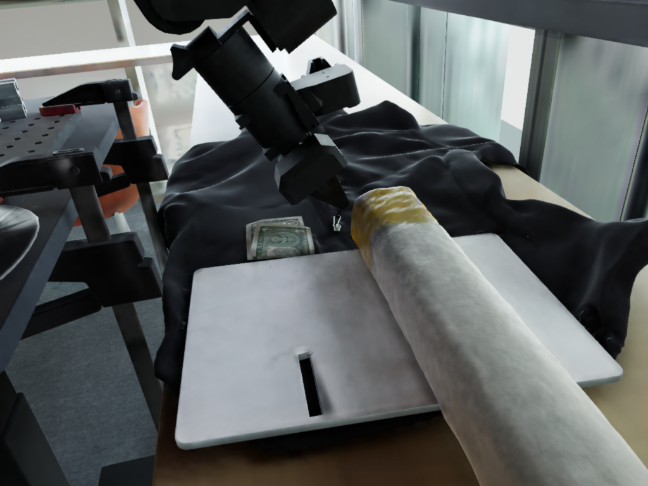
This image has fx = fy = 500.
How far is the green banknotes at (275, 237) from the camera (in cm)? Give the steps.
True size ≈ 6.8 cm
Endpoints: (246, 240), (311, 235)
Size in the image = √((311 − 246)² + (240 − 235)²) = 65 px
Distance from the camera = focal length × true size / size in the image = 500 × 6.8 / 65 = 52.3 cm
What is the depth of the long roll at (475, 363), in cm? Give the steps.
True size ≈ 6.8 cm
Endpoints: (436, 396), (524, 323)
Size in the image = √((524 − 436)² + (396 − 323)²) = 114 px
Distance from the camera = focal length × true size / size in the image = 500 × 6.8 / 114 = 29.8 cm
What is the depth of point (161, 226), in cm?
62.8
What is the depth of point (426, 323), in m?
0.317
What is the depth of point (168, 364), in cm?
37.5
